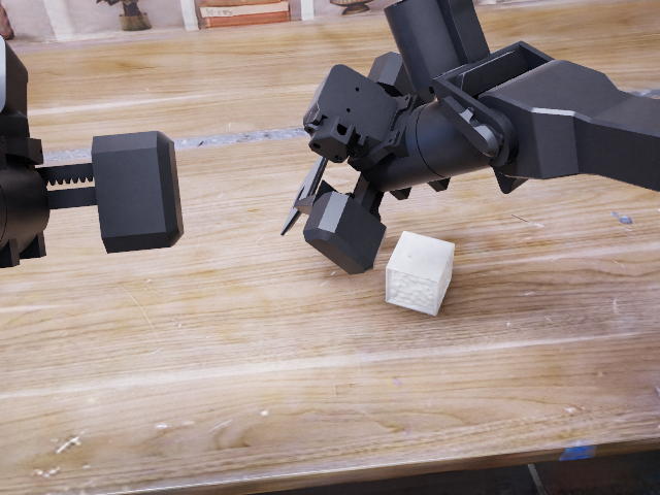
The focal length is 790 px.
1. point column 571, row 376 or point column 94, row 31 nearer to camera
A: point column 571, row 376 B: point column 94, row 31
A
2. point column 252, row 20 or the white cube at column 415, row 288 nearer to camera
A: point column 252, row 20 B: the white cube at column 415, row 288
B
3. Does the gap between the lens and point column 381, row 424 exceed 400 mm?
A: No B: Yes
B
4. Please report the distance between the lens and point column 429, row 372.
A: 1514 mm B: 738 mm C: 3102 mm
B
